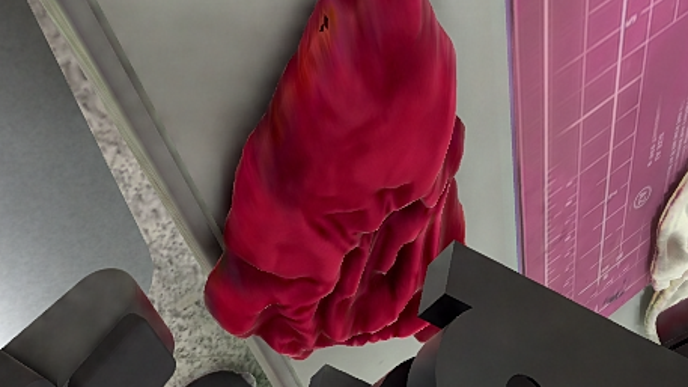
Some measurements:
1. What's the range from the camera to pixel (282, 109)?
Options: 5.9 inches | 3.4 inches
5.9 inches
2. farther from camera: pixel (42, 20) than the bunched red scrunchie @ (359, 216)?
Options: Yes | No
Yes
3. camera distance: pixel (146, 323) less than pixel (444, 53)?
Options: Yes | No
Yes
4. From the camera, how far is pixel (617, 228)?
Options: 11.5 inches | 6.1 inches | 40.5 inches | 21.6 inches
11.5 inches
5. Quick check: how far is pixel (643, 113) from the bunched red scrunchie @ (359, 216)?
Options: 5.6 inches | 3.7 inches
5.6 inches
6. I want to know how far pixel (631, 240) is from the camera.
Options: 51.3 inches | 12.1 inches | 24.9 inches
12.1 inches
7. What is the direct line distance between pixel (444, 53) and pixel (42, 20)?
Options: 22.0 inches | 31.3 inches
31.3 inches
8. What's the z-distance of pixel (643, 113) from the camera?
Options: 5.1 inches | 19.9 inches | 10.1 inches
10.1 inches
